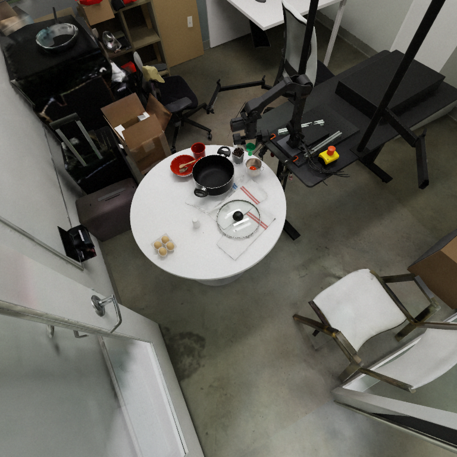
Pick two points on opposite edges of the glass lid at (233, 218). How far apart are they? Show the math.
Real size ≈ 24.4 cm
Edge pixels: (216, 218), (260, 218)
Apparent size = 260 - 216 = 44 px
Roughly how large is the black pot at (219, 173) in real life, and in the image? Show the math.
Real size ≈ 24.7 cm
Edge pixels: (192, 173), (234, 169)
Apparent size = √((234 - 192)² + (173 - 169)²) = 42 px
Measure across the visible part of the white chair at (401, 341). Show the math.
Real size ≈ 64.4 cm
Edge pixels: (349, 273), (431, 380)
Apparent size = √((431 - 349)² + (380 - 273)²) = 135 px
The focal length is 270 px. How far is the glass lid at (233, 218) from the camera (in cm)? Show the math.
Distance from the camera = focal length × real size / apparent size = 270 × 24.4 / 44 = 149.7 cm
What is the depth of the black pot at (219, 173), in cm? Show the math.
Distance from the camera = focal length × real size / apparent size = 270 × 24.7 / 42 = 158.8 cm
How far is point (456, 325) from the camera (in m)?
1.228
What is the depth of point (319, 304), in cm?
154.4
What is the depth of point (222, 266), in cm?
138.0
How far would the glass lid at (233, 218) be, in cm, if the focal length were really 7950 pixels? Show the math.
Distance from the camera = focal length × real size / apparent size = 7950 × 24.4 / 44 = 4408.6 cm
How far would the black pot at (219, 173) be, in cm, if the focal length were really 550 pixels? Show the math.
Distance from the camera = focal length × real size / apparent size = 550 × 24.7 / 42 = 323.5 cm
